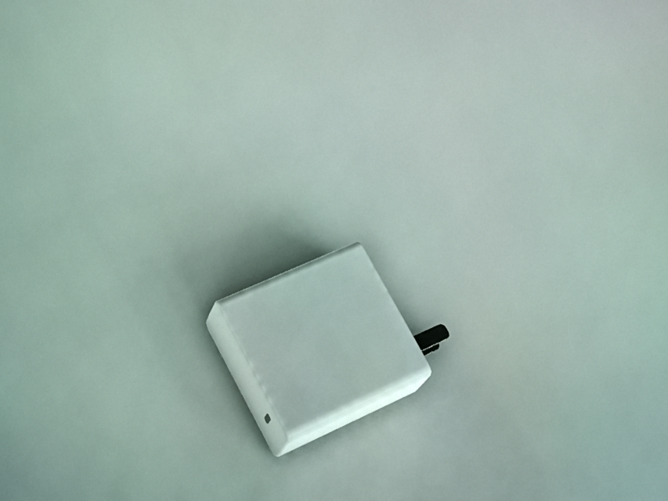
From the camera, how far is the spot at <115, 272>? Roughly is fine. -> 58 cm
So how far away from us is the white charger at <294, 377> in this picture? Roughly is fine. -> 56 cm
Please tell me the depth of the spot at <613, 462> as seen from the camera. Roughly is fine. -> 60 cm
